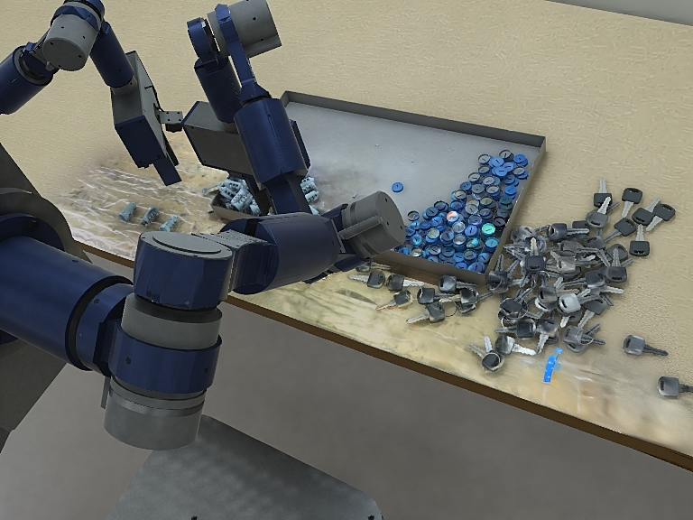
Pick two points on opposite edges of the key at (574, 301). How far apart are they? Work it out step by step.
True size ≈ 5.5 cm
Edges: (559, 305), (599, 295)
Size in the image = √((599 - 559)² + (305 - 295)²) = 41 px
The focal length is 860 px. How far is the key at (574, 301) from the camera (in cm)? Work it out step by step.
Depth = focal length · true size / size in the image = 860 · 5.5 / 41 = 115.4 cm
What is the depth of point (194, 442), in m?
1.774
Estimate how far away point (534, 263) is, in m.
1.158
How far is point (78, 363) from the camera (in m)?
0.691
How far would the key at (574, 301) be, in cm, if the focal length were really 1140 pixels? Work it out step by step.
Depth = focal length · true size / size in the image = 1140 · 5.5 / 41 = 152.9 cm
